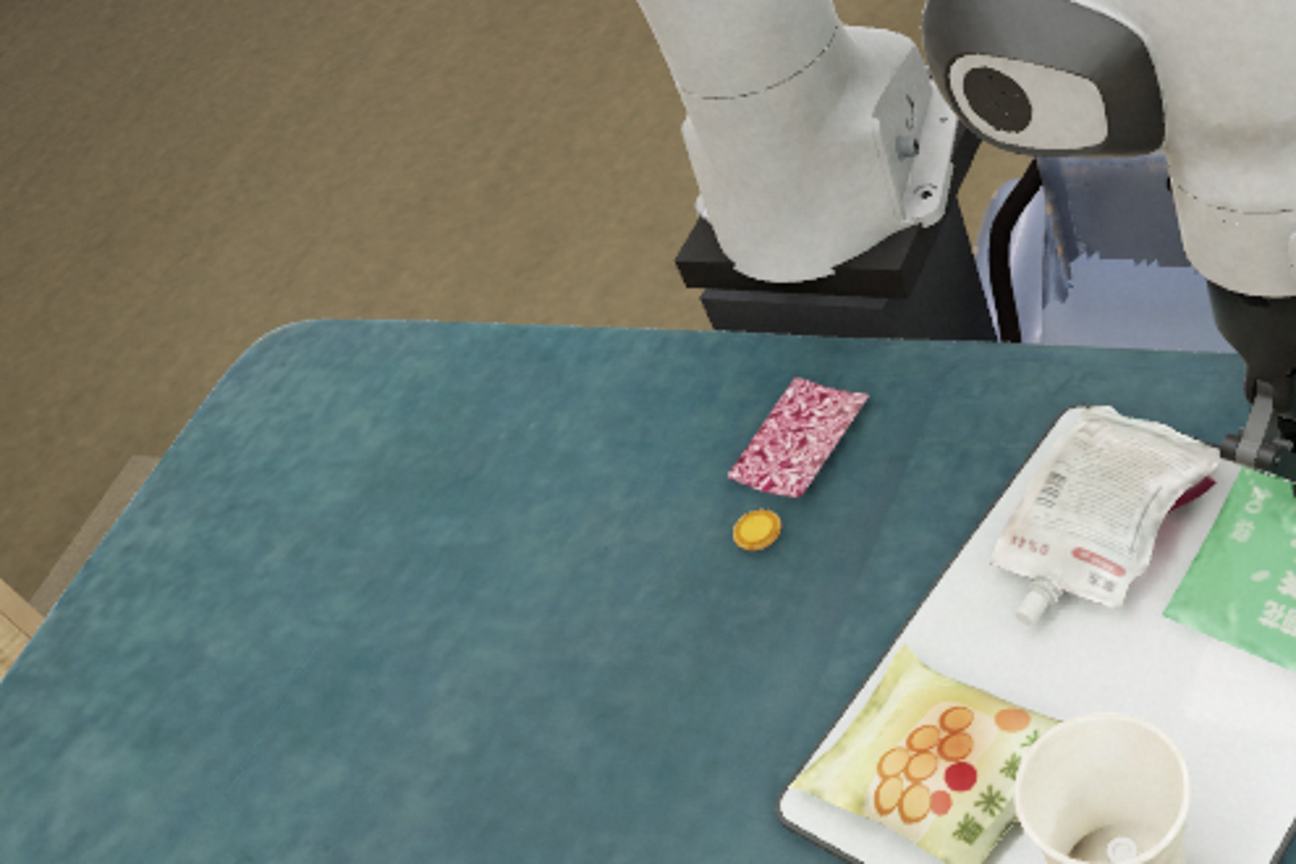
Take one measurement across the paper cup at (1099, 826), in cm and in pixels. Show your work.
Physical size ≈ 6.5 cm
Edges: (1021, 826), (1185, 826)
Size in pixels = 1185 - 1021 = 164 px
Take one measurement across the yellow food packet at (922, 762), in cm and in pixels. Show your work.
Physical size ≈ 8.5 cm
Edges: (890, 829), (962, 681)
Size in pixels = √((962 - 890)² + (829 - 681)²) = 165 px
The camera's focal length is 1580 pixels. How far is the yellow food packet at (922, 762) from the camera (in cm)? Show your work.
Distance from the camera = focal length · physical size / size in pixels = 1580 · 8.5 / 165 = 81.4 cm
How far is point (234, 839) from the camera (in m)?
0.910
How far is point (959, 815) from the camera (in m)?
0.741
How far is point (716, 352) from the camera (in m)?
1.057
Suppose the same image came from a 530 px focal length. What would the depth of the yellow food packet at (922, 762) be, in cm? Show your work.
Distance from the camera = focal length · physical size / size in pixels = 530 · 8.5 / 165 = 27.3 cm
